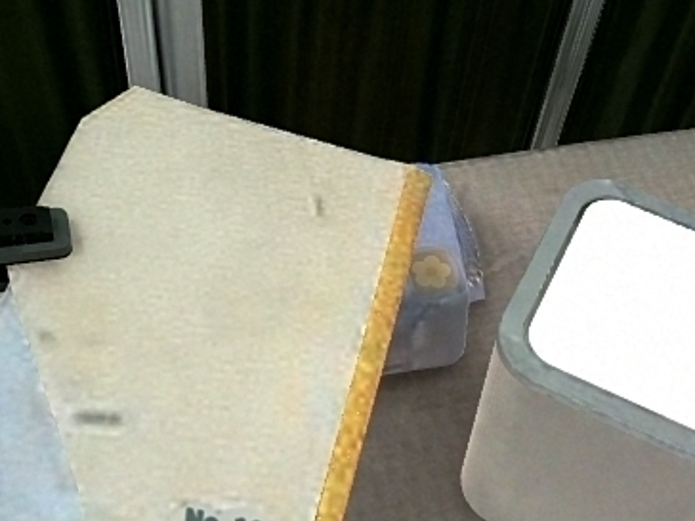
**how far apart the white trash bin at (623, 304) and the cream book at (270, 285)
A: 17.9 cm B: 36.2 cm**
A

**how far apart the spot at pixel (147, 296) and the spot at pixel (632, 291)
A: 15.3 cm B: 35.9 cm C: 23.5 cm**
C

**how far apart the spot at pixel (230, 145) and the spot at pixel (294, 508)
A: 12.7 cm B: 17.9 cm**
B

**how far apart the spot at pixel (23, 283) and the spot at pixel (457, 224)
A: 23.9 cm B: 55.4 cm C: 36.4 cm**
C

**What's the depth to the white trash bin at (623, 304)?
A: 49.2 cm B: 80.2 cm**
A

